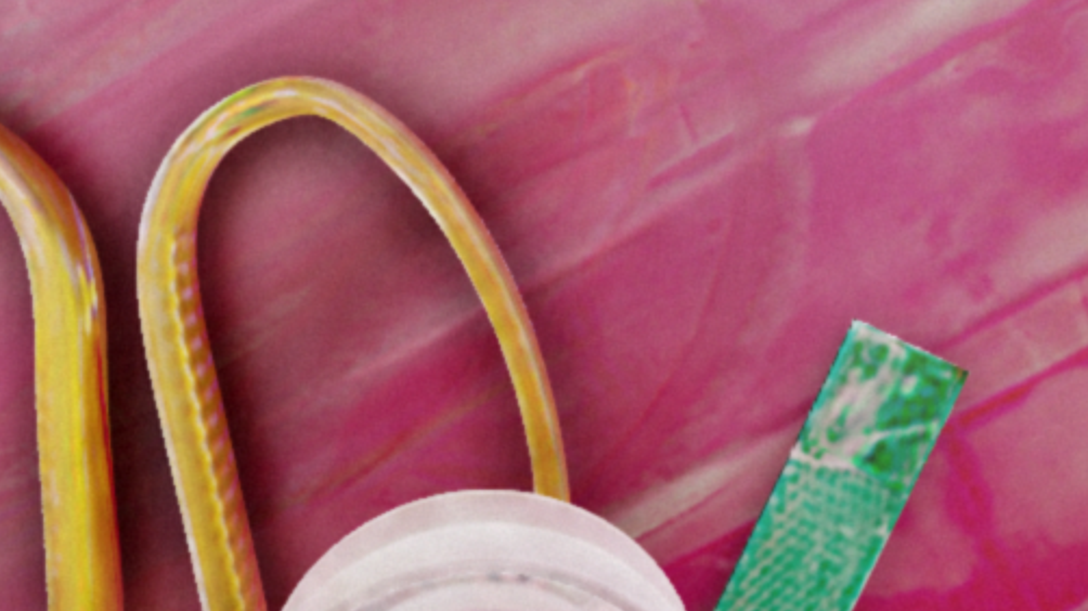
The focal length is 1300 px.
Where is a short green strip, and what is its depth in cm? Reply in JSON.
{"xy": [792, 560], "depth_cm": 15.7}
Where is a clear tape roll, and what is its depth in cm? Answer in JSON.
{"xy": [529, 566], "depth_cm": 9.7}
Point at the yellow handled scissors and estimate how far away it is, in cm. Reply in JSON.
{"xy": [68, 330], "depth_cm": 14.1}
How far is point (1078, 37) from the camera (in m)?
0.148
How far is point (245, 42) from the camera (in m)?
0.148
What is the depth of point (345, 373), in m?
0.155
